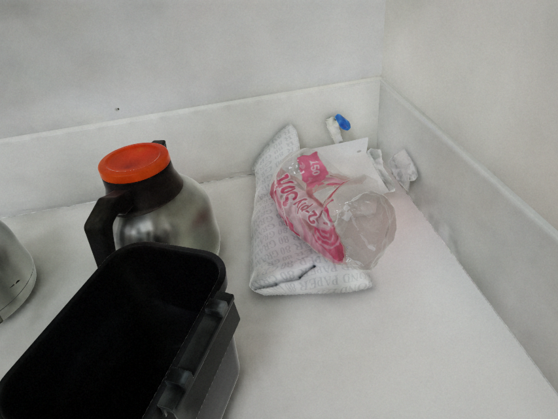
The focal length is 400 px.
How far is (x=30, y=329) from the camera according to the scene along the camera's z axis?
54.1 cm

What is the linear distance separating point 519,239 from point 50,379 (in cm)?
46.5

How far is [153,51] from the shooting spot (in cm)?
64.9

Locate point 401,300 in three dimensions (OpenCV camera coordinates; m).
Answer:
(0.157, 0.117, 0.520)

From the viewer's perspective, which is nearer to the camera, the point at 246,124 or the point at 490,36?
the point at 490,36

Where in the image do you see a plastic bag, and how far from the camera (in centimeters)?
(350,213), 46.7 centimeters

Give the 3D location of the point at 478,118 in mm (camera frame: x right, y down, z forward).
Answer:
(232, -105, 473)

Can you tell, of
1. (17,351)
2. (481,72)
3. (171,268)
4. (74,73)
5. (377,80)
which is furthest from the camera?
(377,80)

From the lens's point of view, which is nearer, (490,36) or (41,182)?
(490,36)

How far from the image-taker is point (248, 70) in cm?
69.3

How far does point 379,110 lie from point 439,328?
0.429 m

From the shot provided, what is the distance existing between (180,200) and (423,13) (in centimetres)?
41.5

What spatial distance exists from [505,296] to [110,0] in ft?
2.200

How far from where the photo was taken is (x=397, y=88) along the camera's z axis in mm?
681

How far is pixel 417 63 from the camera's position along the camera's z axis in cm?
59.4

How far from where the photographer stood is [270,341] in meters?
0.491

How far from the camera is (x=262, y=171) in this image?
0.723 meters

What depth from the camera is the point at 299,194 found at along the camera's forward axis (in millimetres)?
542
